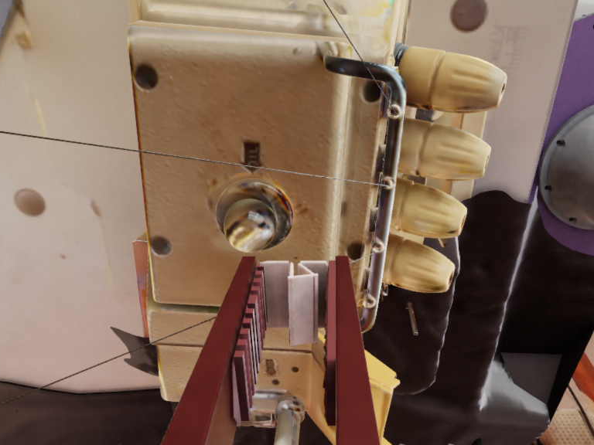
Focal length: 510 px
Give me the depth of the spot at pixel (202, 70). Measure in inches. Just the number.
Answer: 7.6
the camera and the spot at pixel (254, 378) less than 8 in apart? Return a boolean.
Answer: True
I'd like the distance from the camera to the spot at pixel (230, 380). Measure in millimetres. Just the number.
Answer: 116
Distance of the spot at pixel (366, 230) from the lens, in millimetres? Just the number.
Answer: 228
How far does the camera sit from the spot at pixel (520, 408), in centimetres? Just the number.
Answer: 58.2
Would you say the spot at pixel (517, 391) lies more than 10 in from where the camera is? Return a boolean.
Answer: True
